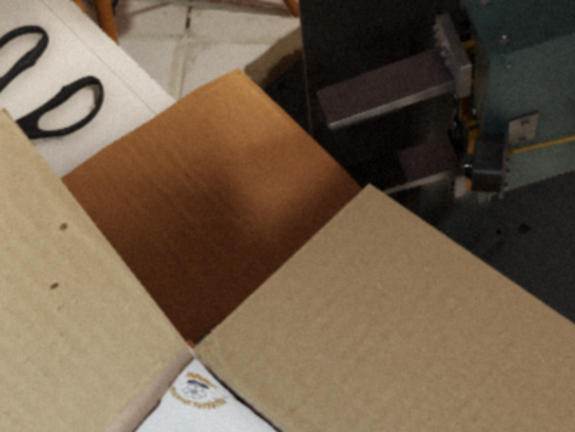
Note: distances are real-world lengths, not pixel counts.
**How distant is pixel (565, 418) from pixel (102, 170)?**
31.3 cm

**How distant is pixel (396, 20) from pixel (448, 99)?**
10.4 cm

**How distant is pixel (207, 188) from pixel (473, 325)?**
21.2 cm

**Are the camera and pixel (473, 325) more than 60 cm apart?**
no

